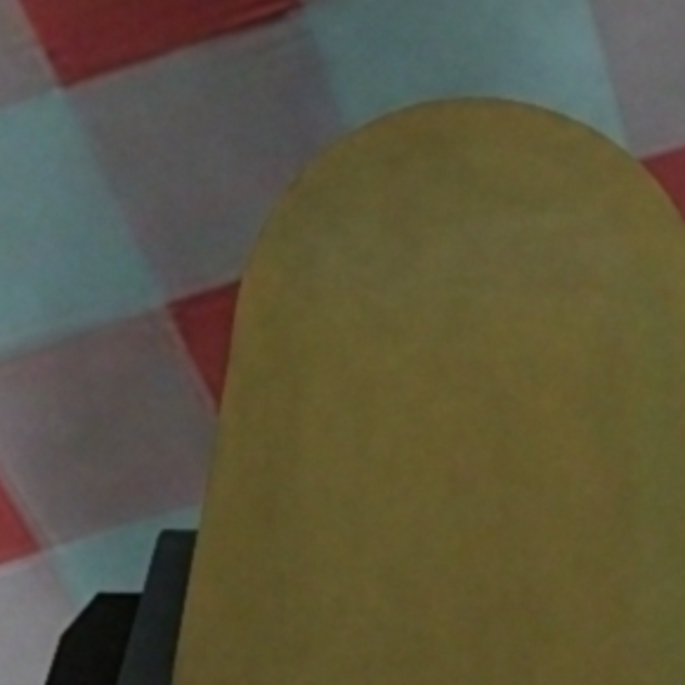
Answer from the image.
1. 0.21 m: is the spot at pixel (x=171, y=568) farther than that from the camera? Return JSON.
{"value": false}
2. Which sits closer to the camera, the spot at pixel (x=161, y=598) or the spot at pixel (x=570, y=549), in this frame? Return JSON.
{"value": "spot at pixel (x=570, y=549)"}
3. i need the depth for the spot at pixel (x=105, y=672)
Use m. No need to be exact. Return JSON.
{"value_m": 0.13}
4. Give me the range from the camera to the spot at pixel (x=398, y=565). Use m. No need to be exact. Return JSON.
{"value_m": 0.10}
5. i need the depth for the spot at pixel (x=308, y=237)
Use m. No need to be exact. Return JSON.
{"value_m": 0.11}
